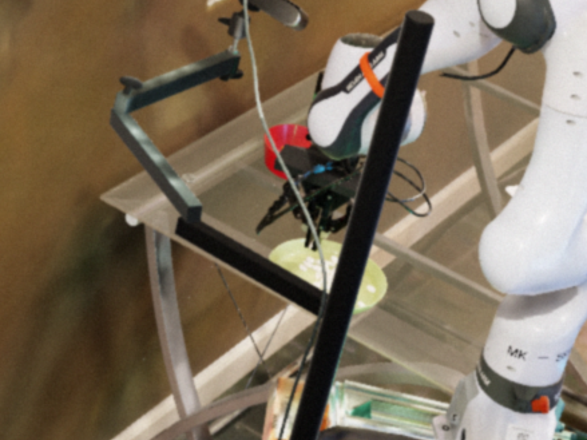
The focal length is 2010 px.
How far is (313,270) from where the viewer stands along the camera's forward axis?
308.4 cm

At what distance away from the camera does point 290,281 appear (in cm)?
239.6

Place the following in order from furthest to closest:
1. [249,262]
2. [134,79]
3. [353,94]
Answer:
[353,94] > [134,79] > [249,262]

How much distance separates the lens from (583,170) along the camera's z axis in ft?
8.323

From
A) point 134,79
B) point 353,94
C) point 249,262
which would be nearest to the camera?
point 249,262

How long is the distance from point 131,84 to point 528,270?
561 millimetres

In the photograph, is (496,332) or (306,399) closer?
(306,399)

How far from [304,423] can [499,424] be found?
355 millimetres

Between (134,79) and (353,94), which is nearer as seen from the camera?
(134,79)

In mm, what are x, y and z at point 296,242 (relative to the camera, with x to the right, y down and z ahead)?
(4, 35, 3113)

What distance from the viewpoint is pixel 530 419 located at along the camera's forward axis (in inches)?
106.12

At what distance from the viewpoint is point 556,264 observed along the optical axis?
2.557 metres

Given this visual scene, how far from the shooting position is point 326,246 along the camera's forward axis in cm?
313.2

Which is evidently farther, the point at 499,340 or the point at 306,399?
the point at 499,340

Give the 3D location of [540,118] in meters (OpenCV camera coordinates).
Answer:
(0.316, -0.130, 2.566)

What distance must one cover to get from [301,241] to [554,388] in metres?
0.569

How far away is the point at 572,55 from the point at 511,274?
11.32 inches

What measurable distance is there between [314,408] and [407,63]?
0.482 metres

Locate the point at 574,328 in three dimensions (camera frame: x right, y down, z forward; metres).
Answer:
(0.372, 0.144, 2.657)

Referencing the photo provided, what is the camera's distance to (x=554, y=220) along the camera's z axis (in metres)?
2.546

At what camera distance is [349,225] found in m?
2.308

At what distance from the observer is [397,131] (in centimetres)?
223.2

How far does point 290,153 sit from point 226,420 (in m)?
1.066
